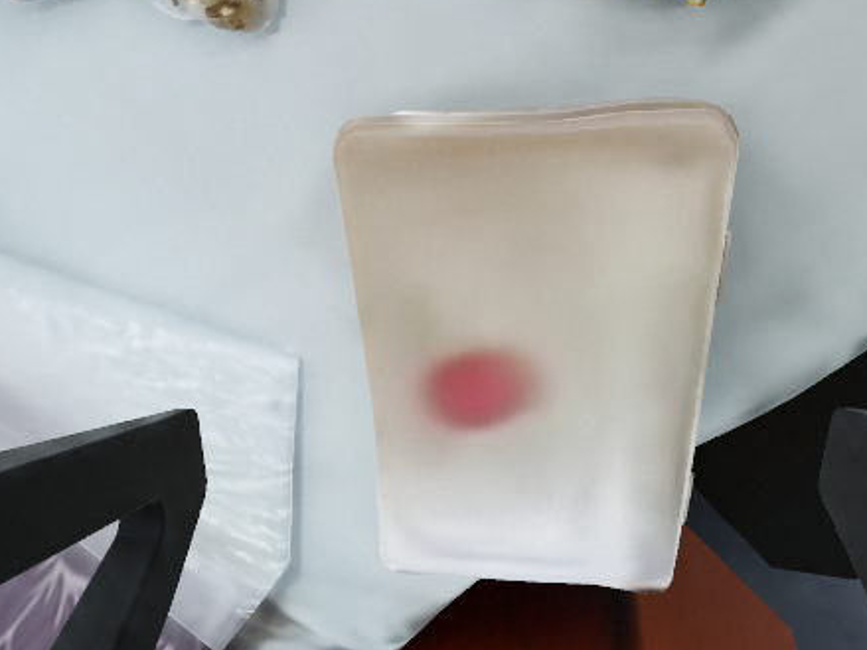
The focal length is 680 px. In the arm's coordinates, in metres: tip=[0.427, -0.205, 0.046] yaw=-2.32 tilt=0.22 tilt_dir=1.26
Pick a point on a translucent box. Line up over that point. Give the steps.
Translucent box: at (496, 257)
Spot straight below the gripper: (533, 341)
Gap right in the picture: about -0.007 m
Gap up in the picture: about 0.017 m
Picture right, in the arm's axes = (cos(yaw), sin(yaw)) = (cos(-2.32), sin(-2.32)) = (-0.681, -0.732)
Picture up, in the arm's axes = (-sin(yaw), cos(yaw)) = (0.732, -0.681)
Move = gap right * picture right + gap up * picture up = -0.007 * (-0.681, -0.732) + 0.017 * (0.732, -0.681) = (0.017, -0.006) m
Goal = tip + move = (0.427, -0.205) + (0.017, -0.006) = (0.444, -0.211) m
Length of the move = sqrt(0.017^2 + (-0.006)^2) = 0.018 m
Lined up before the move (within 0.02 m)? 0.018 < 0.02, so yes
